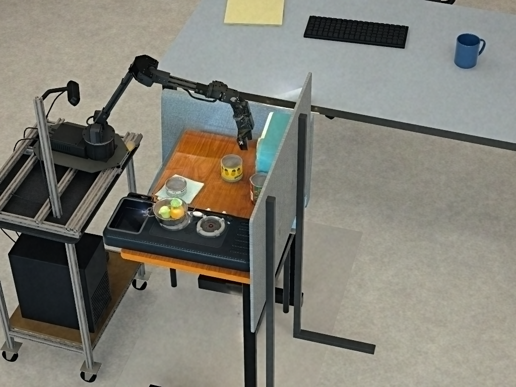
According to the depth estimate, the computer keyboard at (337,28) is 3.9 m from the camera.
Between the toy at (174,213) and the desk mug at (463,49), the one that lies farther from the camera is the desk mug.
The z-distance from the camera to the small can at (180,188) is 3.3 m.
